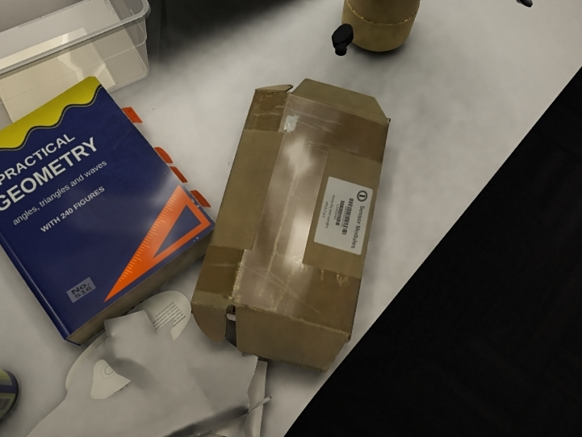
The segment joining the brown cardboard box near (315,205) and the crumpled plastic bag near (199,392) has a length of 21.8 cm.
From where the picture was taken, the crumpled plastic bag near (199,392) is about 46.6 cm away.
The distance from the camera to the off-white paper near (175,300) is 51.3 cm.
